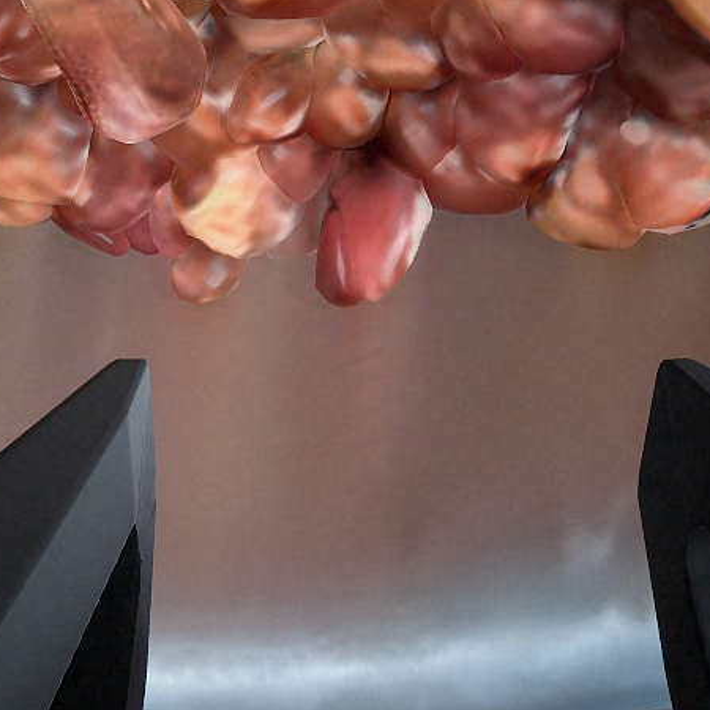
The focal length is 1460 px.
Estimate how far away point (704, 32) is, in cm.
23.0
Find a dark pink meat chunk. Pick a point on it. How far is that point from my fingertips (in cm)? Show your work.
Where the fingertips would meet: at (400, 421), depth ~ 12.3 cm
Dark pink meat chunk: at (106, 62), depth ~ 23.1 cm
Forward = object depth - fingertip depth = 23.1 - 12.3 = 10.8 cm
Right of the fingertips ~ -3.8 cm
Down from the fingertips ~ -5.3 cm
Straight-line distance = sqrt(forward**2 + right**2 + down**2) = sqrt(10.8**2 + (-3.8)**2 + (-5.3)**2) = 12.6 cm
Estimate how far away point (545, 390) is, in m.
0.27
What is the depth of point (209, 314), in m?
0.29
